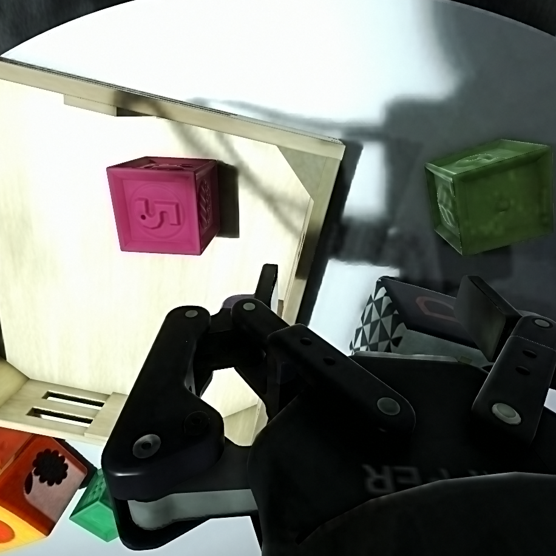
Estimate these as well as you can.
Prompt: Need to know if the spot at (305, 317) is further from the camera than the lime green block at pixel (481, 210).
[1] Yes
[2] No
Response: [1]

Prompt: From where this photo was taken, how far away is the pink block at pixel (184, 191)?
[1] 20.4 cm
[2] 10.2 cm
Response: [1]

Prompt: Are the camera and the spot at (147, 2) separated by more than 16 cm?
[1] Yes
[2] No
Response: [1]

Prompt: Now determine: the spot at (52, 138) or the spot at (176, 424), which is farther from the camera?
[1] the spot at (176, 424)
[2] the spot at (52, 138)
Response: [2]

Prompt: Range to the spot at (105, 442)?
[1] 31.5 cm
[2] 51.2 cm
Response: [1]

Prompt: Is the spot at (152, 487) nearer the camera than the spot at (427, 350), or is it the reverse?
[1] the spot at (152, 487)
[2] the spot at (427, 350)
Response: [1]

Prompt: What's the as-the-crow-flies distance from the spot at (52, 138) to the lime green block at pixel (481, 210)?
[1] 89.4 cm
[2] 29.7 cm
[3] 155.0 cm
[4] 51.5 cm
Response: [2]

